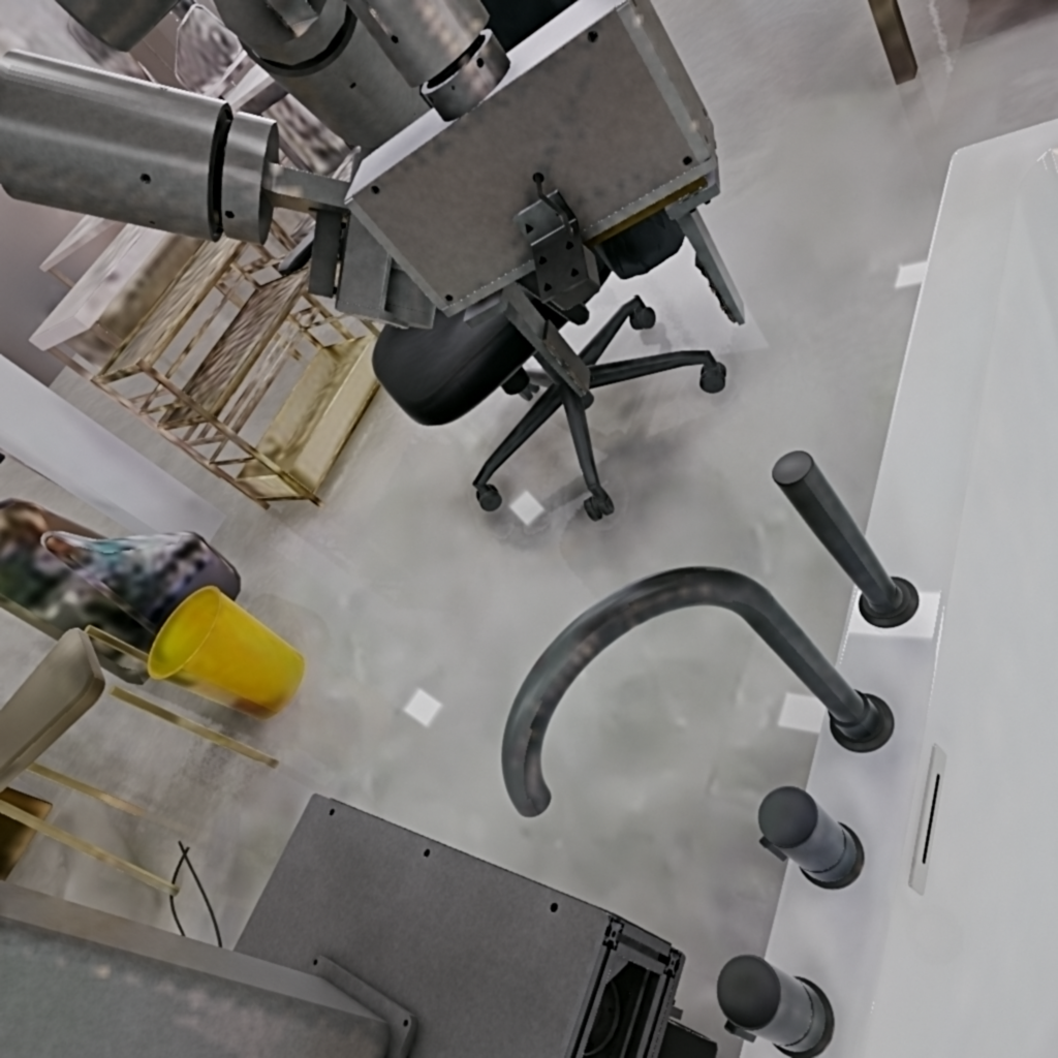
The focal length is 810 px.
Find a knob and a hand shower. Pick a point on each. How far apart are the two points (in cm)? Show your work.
Knob: at (798, 819), depth ~ 50.9 cm
Hand shower: at (788, 470), depth ~ 53.1 cm
Gap across the image ~ 22.1 cm
Depth gap = 53.1 - 50.9 = 2.2 cm
Total distance = sqrt(gap across the image**2 + depth gap**2) = sqrt(22.1**2 + 2.2**2) = 22.2 cm
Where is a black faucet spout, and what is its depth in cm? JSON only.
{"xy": [656, 599], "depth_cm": 43.4}
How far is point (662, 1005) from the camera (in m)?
0.857
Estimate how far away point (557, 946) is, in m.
0.795
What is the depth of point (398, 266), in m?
0.597
